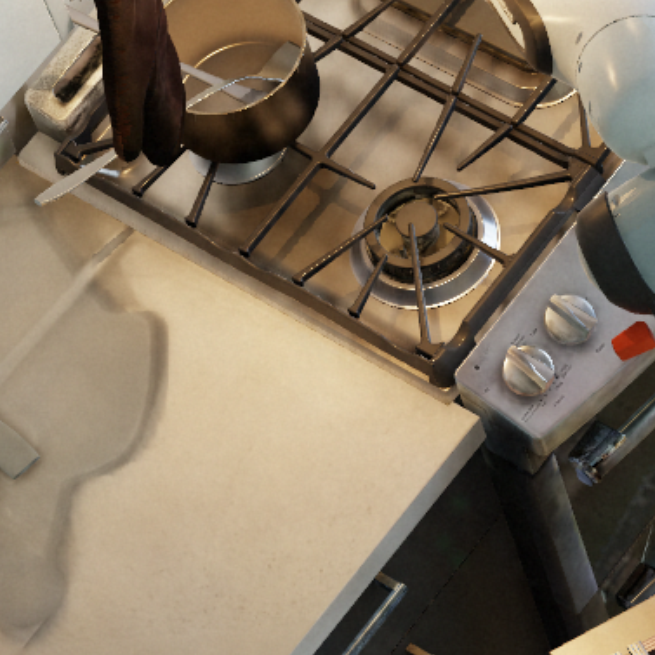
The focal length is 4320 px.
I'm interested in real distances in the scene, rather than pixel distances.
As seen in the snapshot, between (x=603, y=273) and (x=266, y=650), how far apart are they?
0.692 m

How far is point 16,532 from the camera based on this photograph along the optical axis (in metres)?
4.332

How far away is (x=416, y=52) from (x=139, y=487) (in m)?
0.553

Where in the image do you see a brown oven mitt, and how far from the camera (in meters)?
[150,86], 4.062 meters

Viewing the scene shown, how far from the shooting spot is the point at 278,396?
4353 millimetres

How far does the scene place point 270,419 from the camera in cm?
434.1

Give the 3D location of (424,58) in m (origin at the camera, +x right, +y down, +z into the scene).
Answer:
(0.103, -0.285, 4.574)

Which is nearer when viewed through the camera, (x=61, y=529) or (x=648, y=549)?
(x=61, y=529)

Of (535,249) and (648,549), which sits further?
(648,549)

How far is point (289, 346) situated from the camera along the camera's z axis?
4.382 metres

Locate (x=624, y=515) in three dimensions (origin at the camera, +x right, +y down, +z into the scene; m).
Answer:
(0.315, 0.199, 4.588)

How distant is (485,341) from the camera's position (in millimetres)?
4296

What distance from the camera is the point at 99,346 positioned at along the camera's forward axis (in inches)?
174.38

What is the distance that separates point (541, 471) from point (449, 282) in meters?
0.216

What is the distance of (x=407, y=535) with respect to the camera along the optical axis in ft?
14.049

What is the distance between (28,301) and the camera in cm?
447.7

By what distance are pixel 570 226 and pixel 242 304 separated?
1.144 feet
